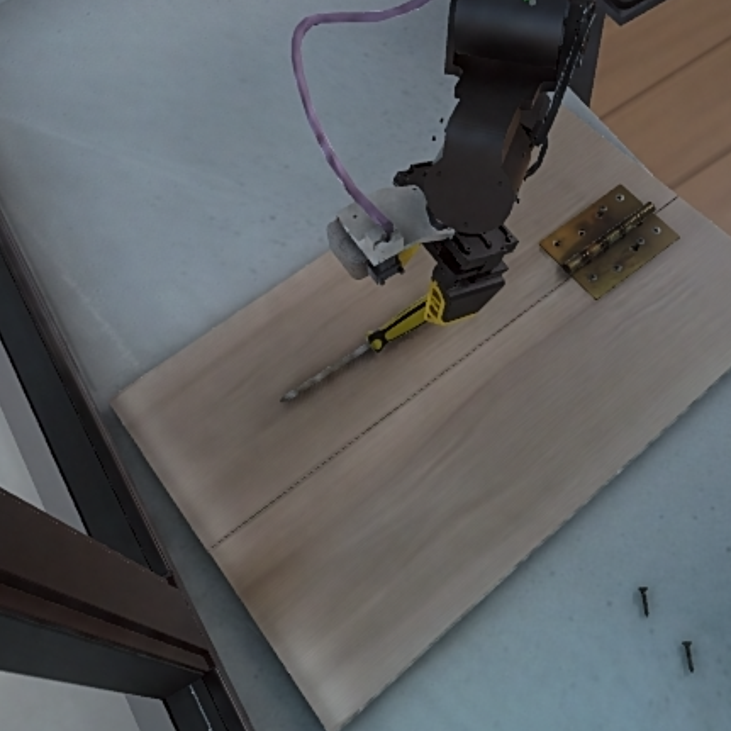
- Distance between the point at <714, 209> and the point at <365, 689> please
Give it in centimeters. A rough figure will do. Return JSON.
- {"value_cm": 130}
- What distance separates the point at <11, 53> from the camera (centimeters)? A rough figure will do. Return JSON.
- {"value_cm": 99}
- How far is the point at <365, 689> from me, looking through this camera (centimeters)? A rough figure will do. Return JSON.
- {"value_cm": 65}
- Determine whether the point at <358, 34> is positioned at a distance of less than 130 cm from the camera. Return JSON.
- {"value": true}
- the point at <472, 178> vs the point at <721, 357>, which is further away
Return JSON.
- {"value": "point at <721, 357>"}
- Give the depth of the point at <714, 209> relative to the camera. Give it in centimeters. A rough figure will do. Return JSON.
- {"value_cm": 163}
